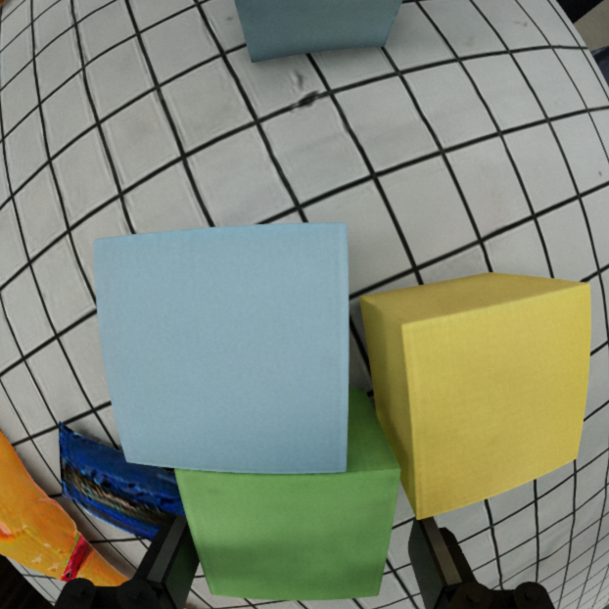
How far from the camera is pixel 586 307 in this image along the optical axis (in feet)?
0.27

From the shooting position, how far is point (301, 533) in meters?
0.09

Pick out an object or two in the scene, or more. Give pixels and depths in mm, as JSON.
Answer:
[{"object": "green cube", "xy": [304, 513], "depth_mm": 92}, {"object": "yellow cube", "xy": [451, 366], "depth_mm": 85}, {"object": "light blue cube", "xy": [246, 326], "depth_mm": 84}]

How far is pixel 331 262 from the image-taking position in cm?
8.2

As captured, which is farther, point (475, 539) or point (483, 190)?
point (475, 539)

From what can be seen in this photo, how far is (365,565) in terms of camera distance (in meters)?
0.10

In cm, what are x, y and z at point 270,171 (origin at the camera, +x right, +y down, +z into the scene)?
(-1.6, -6.1, 14.6)

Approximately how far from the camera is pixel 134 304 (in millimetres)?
83

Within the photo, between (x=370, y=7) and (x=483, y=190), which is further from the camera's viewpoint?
(x=483, y=190)

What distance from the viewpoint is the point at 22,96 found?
0.14 metres

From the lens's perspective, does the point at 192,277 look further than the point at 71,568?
No

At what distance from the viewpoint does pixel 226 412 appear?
0.09m

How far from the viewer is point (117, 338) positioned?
84 mm

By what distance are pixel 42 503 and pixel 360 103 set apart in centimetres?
30.8

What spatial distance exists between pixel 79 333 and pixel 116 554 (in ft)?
0.59

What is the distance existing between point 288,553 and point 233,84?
20.4 centimetres

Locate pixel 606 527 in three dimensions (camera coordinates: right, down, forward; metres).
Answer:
(0.299, 0.221, 0.181)

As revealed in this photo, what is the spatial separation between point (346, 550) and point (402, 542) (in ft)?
0.38
